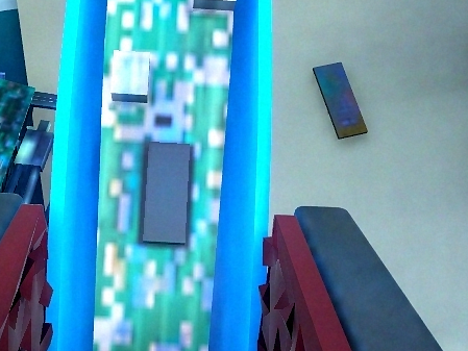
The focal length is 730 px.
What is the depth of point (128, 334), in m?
0.077
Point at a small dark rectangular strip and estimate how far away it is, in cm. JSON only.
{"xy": [341, 119], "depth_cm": 27.1}
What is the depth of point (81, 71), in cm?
8.7
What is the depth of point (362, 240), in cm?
6.5
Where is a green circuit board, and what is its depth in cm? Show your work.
Location: (139, 206)
Opposite edges: (99, 180), (220, 189)
Apparent size = sqrt((220 - 99)^2 + (189 - 180)^2) = 121 px
Real size: about 1.4 cm
Depth = focal length * real size / apparent size = 730 * 1.4 / 121 = 8.4 cm
